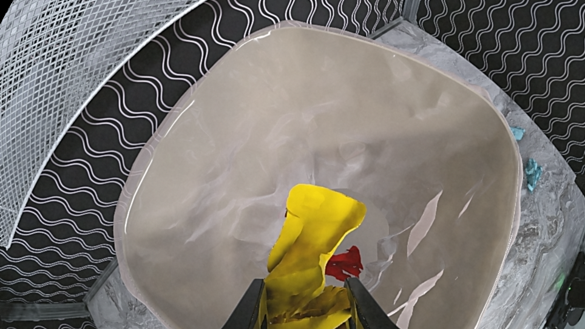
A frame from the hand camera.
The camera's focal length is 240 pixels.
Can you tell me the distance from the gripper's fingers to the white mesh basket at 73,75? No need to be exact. 0.24 m
